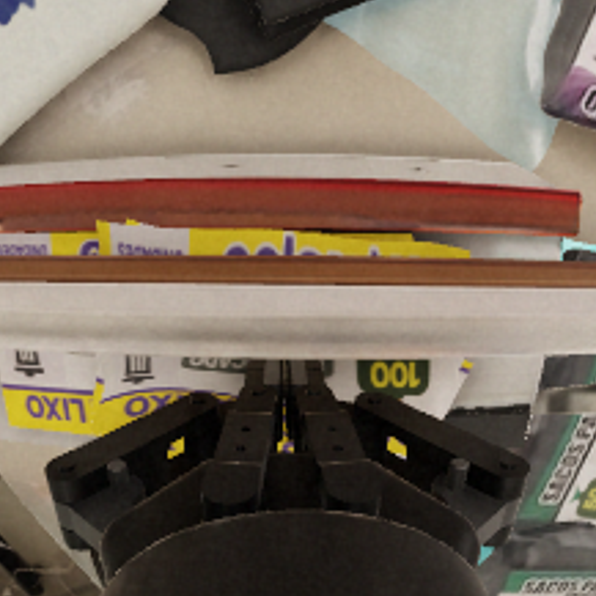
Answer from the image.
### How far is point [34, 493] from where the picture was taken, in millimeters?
313 millimeters or so.

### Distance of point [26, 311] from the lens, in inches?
Roughly 5.1 inches from the viewpoint.

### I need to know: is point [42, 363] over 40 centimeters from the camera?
no

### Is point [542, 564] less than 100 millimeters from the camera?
no

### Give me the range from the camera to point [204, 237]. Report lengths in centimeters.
I'd estimate 19.4 centimeters.

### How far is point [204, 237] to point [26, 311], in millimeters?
That's roughly 80 millimeters.

